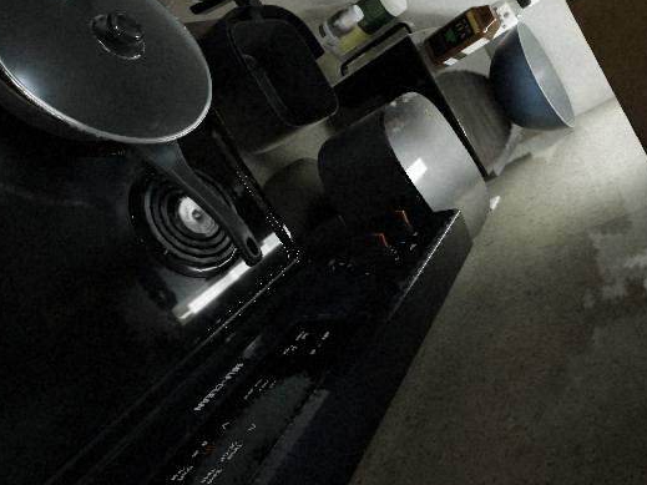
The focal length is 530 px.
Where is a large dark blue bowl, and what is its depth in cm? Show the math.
Location: (517, 90)
Endpoints: (502, 39), (548, 131)
Apparent span = √((548 − 502)² + (131 − 39)²) = 103 px
Actual span ≈ 24.6 cm
Depth = focal length × actual span / apparent span = 530 × 24.6 / 103 = 126.6 cm
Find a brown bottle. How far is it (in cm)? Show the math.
Location: (454, 34)
Endpoints: (428, 58), (516, 0)
Apparent span = √((516 − 428)² + (58 − 0)²) = 105 px
Actual span ≈ 19.6 cm
Depth = focal length × actual span / apparent span = 530 × 19.6 / 105 = 98.9 cm
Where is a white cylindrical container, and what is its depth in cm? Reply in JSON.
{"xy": [334, 29], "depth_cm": 112.2}
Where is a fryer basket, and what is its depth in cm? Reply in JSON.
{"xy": [288, 80], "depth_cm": 107.3}
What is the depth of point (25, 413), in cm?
50.6
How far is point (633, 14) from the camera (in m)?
0.582
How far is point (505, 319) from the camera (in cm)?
62.0
